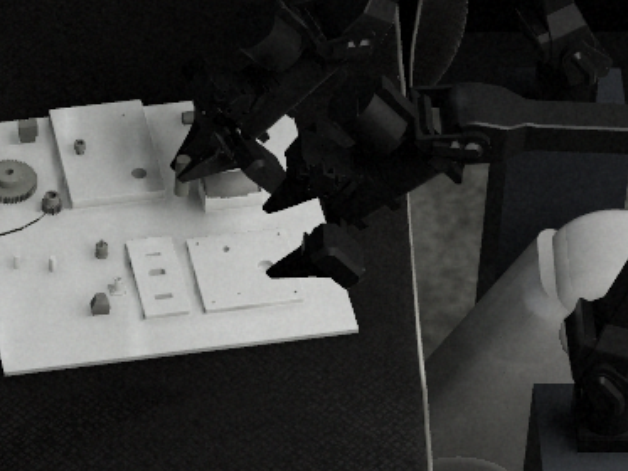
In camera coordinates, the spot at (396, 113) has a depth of 3.98 meters.
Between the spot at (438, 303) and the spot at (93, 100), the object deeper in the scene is the spot at (438, 303).
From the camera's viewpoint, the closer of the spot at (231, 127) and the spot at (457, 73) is the spot at (231, 127).
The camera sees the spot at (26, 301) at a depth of 4.42 meters.
